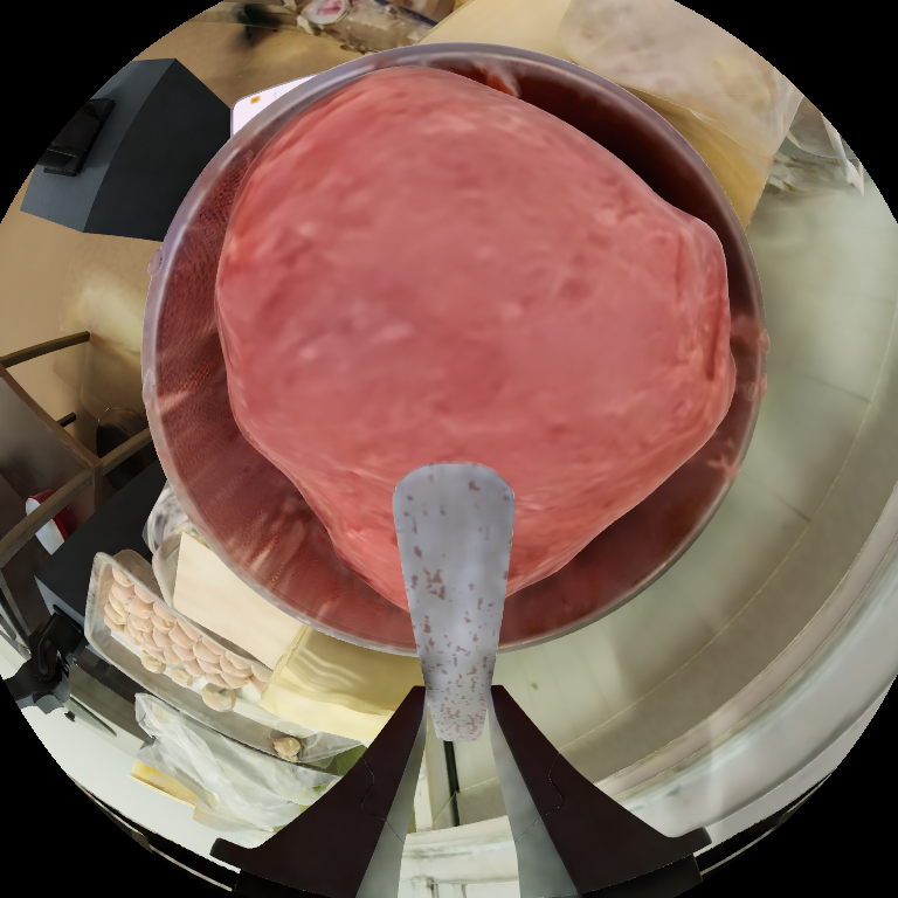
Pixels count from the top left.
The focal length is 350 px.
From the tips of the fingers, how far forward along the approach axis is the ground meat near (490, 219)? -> 0.3 inches.
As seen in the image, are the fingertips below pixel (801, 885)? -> No.
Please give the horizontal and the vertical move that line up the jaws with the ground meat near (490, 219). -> Right 0.2 inches, up 5.1 inches.
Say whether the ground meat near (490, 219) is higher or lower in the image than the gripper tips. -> Higher.
